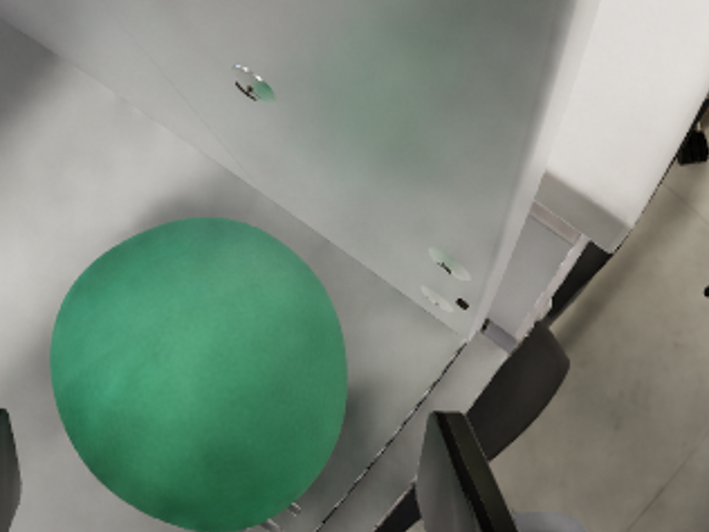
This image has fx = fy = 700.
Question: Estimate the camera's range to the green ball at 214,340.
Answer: Estimated at 117 mm.

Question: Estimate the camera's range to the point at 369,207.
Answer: Estimated at 125 mm.

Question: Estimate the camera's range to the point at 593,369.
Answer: Estimated at 931 mm.

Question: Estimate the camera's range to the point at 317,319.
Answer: Estimated at 134 mm.

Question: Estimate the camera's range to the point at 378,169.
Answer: Estimated at 103 mm.

